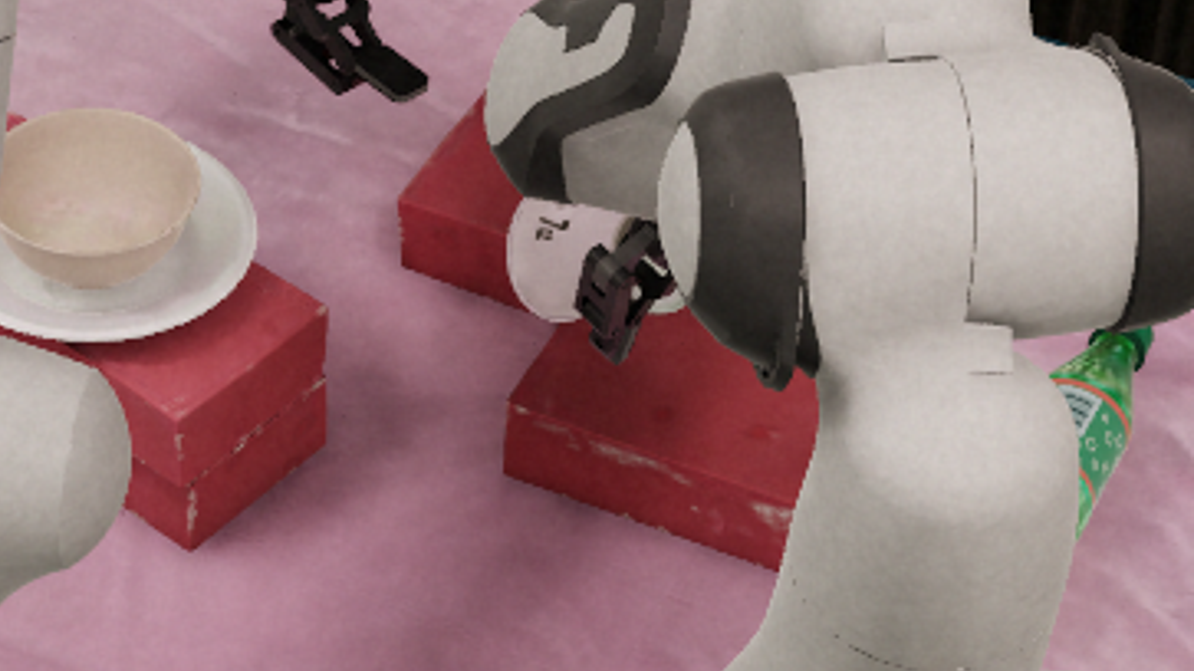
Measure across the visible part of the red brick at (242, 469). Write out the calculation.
Real span ≈ 11.9 cm
Opposite edges: (136, 516), (325, 434)
Apparent span = √((325 - 136)² + (516 - 434)²) = 206 px
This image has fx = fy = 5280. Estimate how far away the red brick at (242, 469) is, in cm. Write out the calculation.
Distance = focal length · real span / apparent span = 5280 · 11.9 / 206 = 305.0 cm
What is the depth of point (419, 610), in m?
2.821
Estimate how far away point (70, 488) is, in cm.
238.3
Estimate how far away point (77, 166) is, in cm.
287.5
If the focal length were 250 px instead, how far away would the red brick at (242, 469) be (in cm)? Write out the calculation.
Distance = focal length · real span / apparent span = 250 · 11.9 / 206 = 14.4 cm
